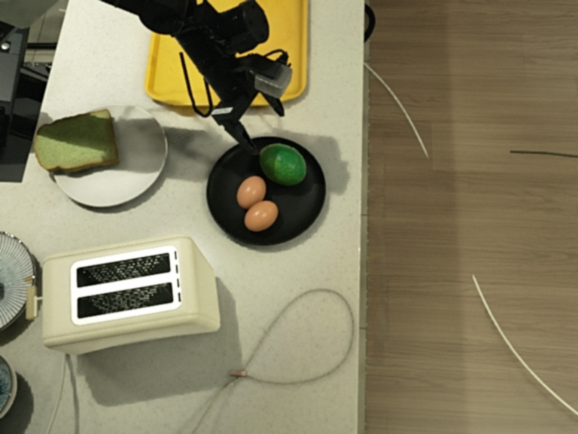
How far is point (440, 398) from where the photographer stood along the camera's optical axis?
1.674 meters

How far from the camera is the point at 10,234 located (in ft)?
3.158

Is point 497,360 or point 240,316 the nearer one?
point 240,316

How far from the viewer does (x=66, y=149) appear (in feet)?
3.336

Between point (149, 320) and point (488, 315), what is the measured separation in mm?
1269

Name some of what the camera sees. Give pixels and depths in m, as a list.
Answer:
- white plate (147,160): 1.034 m
- green fruit (278,169): 0.952 m
- green bread slice (55,152): 1.013 m
- cream toaster (110,312): 0.893 m

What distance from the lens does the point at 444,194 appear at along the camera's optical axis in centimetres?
191.5

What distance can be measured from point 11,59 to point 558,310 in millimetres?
1589

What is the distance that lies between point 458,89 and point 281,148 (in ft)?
4.288

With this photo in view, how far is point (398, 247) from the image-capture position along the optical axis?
1.853 meters

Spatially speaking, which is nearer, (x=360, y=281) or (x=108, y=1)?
(x=108, y=1)

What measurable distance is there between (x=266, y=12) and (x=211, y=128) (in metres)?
0.275

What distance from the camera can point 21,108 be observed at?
186.4 cm

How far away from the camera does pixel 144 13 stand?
2.484 feet

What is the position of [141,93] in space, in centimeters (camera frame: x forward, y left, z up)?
(109.6, 27.6, 23.1)

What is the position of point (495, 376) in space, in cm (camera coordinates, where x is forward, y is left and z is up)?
(169.1, -59.4, -45.8)

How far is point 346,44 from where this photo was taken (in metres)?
1.117

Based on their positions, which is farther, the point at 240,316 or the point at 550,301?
the point at 550,301
